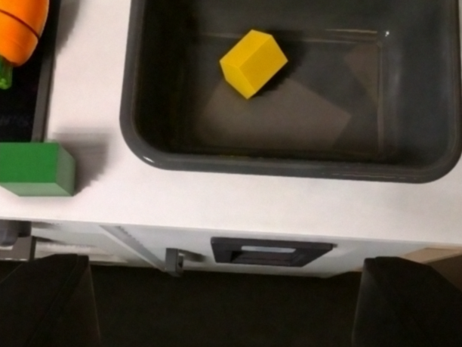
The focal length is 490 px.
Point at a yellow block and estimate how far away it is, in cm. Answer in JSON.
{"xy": [241, 62], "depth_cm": 38.1}
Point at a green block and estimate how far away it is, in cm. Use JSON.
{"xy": [47, 161], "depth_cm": 30.3}
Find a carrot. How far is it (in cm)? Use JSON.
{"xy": [4, 31], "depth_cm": 31.7}
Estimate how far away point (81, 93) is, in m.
0.35
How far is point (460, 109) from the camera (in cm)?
34.5
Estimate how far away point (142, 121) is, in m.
0.35
